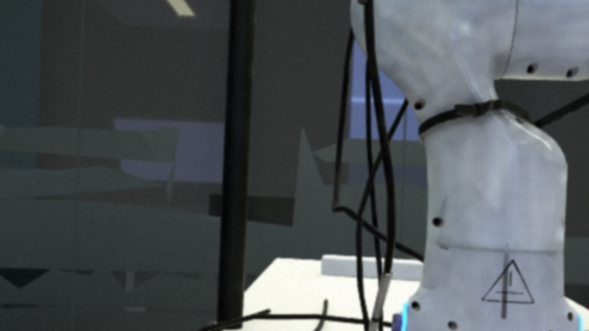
Q: How much further from the camera does the point at (318, 306) appear to be than the point at (419, 20)? Roughly is fine.
A: Around 0.52 m.
Q: What's the camera depth reading for the point at (430, 280)? Roughly is fine.
A: Around 0.54 m.
Q: How far does the camera sit from the point at (477, 226)? Roughly is fine.
A: Around 0.51 m.
Q: What depth does the camera see the point at (425, 264) at? Roughly is fine.
A: Around 0.56 m.
Q: Can you see whether the point at (243, 79) or the point at (251, 297) is farther from the camera?
A: The point at (251, 297).
Q: Calculate the distance from the point at (318, 306) to the point at (243, 79). Roughly is fine.
A: Around 0.39 m.
